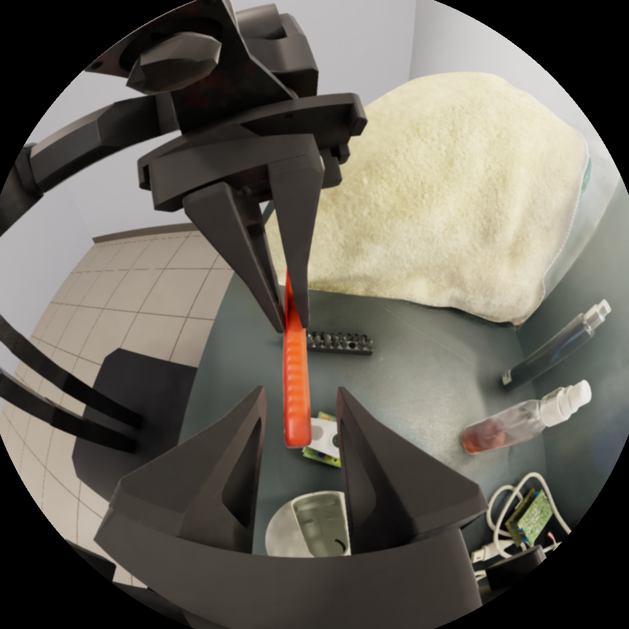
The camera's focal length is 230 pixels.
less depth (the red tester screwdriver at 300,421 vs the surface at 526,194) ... the red tester screwdriver at 300,421
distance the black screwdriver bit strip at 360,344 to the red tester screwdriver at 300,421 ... 14.0 centimetres
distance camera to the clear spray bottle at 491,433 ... 13.0 centimetres
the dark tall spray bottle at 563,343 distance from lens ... 11.9 centimetres
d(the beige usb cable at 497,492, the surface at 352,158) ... 34.9 centimetres
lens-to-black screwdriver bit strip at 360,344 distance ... 22.1 centimetres
